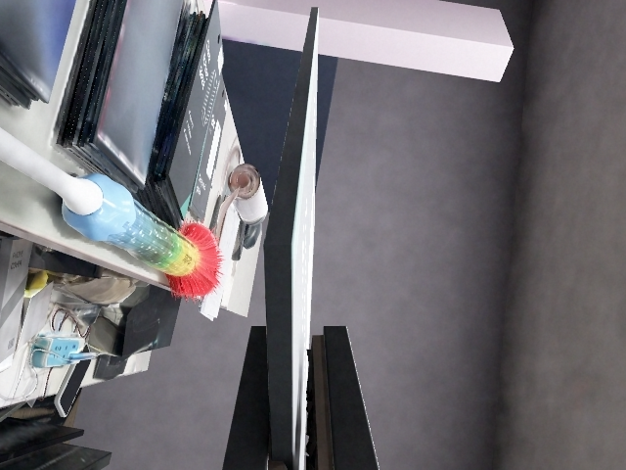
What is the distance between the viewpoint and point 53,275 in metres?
0.952

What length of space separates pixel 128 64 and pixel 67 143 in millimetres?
67

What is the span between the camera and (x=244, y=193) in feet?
2.983

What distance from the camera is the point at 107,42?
30.4cm

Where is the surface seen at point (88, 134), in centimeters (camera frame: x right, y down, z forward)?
(-12.7, -5.7, 29.4)

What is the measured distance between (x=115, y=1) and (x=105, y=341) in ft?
3.464

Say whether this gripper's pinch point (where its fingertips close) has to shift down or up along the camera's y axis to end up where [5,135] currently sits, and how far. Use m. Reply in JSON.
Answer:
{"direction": "up", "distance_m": 0.068}

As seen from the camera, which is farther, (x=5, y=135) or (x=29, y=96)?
(x=29, y=96)

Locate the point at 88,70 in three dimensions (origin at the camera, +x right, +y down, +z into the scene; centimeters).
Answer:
(-13.1, -9.5, 30.3)

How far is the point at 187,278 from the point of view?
0.581 m

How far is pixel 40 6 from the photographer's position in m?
0.237

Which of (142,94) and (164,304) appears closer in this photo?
(142,94)

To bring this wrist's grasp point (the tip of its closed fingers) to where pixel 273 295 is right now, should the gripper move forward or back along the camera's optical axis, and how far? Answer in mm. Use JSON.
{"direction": "back", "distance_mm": 43}

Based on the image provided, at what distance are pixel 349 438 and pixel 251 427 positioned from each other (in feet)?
0.044

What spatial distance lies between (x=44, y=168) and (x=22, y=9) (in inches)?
2.72

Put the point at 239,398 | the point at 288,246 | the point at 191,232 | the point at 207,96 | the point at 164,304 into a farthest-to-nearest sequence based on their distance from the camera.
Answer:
1. the point at 164,304
2. the point at 191,232
3. the point at 207,96
4. the point at 239,398
5. the point at 288,246

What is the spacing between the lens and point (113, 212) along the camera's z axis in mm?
312

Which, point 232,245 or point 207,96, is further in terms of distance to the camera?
point 232,245

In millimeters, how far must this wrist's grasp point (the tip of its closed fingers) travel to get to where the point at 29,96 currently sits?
223

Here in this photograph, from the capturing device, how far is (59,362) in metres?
1.009

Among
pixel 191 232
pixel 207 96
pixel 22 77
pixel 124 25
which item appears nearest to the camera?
pixel 22 77

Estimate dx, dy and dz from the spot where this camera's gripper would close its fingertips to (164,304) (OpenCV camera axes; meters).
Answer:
(-0.445, 0.181, 1.480)

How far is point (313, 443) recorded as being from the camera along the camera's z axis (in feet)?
0.251

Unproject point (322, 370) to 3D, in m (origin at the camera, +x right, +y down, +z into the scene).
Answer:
(0.001, 0.021, 0.084)

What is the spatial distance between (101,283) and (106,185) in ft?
2.473

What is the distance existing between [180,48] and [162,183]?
14.6 centimetres

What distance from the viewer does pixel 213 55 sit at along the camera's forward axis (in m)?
0.521
